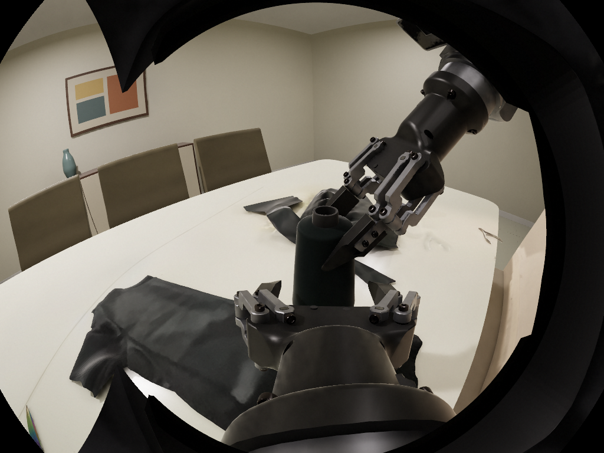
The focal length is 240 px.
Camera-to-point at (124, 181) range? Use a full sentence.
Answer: From the viewpoint of this photo, the point at (124, 181) is 93.3 cm away.
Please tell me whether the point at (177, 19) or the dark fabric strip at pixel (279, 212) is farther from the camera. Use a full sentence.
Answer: From the camera's viewpoint, the farther of the point at (177, 19) and the dark fabric strip at pixel (279, 212) is the dark fabric strip at pixel (279, 212).
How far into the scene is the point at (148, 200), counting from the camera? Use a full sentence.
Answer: The camera is separated from the point at (148, 200) by 101.8 cm.
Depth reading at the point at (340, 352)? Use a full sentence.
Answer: Along the camera's viewing axis, the point at (340, 352) is 7.0 cm out.
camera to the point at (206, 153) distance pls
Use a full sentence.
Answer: The distance between the camera and the point at (206, 153) comes out to 122.7 cm.
